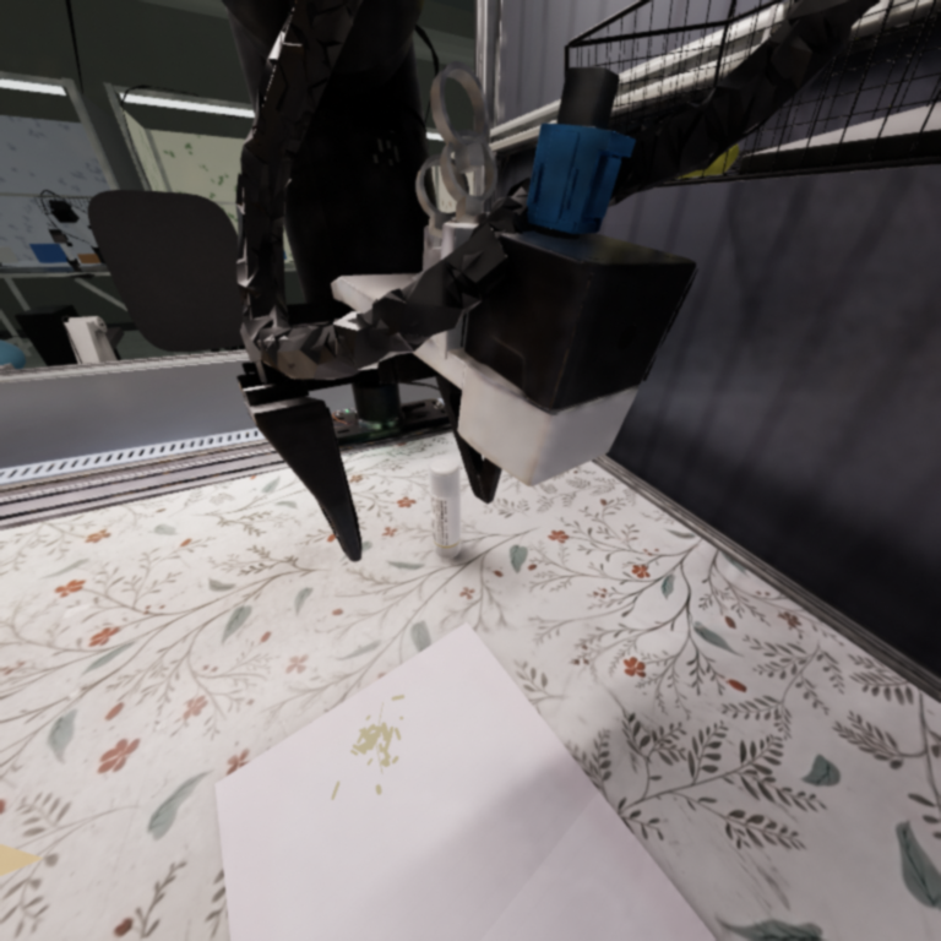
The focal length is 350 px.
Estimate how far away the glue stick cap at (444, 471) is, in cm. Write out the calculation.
Real span ≈ 3.4 cm
Endpoints: (444, 454), (444, 498)
Span in the image = 498 - 454 = 44 px
Depth = focal length × real span / span in the image = 350 × 3.4 / 44 = 27.0 cm
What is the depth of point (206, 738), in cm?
20.3
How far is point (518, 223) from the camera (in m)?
0.063
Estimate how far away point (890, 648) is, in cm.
29.5
